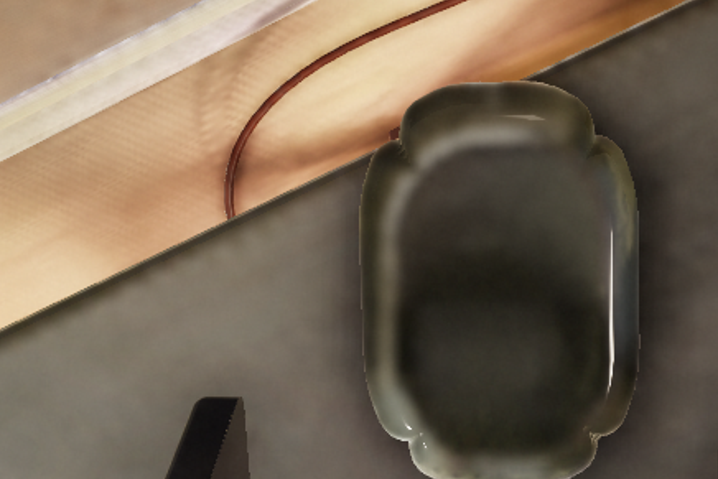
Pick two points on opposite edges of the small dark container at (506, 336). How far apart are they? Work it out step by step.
Physical size ≈ 4.5 cm
Opposite edges: (360, 286), (638, 283)
Size in the image = √((638 − 360)² + (286 − 283)²) = 278 px
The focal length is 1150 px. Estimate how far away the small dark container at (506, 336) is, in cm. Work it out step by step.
Depth = focal length × physical size ÷ size in the image = 1150 × 4.5 ÷ 278 = 18.6 cm
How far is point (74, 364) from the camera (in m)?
0.207
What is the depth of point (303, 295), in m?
0.206
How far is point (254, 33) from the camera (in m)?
0.855
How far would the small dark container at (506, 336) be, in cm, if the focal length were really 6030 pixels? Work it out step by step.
Depth = focal length × physical size ÷ size in the image = 6030 × 4.5 ÷ 278 = 97.6 cm
